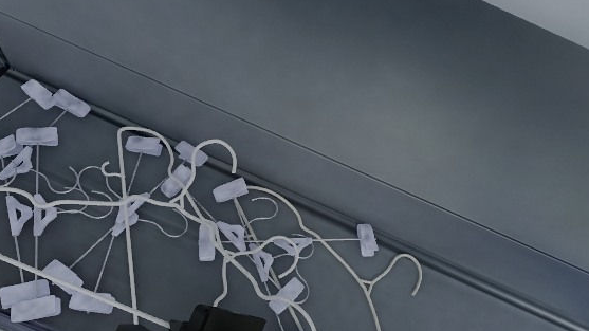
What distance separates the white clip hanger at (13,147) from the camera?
The depth is 64.6 cm.
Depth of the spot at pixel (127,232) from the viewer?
The depth is 62.4 cm.
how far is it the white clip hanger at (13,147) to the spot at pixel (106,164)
I'd say 12.5 cm.
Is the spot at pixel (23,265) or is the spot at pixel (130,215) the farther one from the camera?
The more distant is the spot at pixel (130,215).
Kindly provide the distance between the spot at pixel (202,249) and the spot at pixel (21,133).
It's about 30.4 cm.
